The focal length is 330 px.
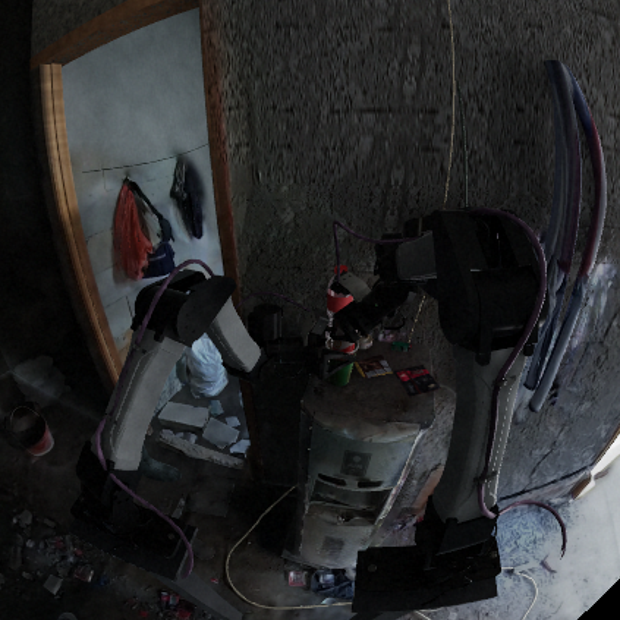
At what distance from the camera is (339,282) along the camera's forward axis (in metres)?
0.644

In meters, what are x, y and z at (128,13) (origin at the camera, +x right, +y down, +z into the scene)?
(-0.557, -0.928, 0.603)

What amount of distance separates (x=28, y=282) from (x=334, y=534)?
6.624 feet

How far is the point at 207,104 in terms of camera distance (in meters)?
0.755

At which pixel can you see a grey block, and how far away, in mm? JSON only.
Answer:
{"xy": [185, 418], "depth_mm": 1961}

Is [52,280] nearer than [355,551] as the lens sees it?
No

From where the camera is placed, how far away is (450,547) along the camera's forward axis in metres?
0.279

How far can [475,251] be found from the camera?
0.257 metres

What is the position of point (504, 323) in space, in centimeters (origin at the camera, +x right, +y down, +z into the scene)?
(16.5, 1.7, 24.5)

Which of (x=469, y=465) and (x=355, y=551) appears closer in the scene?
(x=469, y=465)

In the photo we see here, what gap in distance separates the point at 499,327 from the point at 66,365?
2287mm

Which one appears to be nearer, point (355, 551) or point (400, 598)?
point (400, 598)

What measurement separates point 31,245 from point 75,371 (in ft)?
2.819

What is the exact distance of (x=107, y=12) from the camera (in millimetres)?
599

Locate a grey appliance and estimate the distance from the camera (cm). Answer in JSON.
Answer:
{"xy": [333, 534], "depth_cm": 92.5}

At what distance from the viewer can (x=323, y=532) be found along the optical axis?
938mm

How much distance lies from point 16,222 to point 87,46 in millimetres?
1068

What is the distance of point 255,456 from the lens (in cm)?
147.2

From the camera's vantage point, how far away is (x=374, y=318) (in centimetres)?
61.6
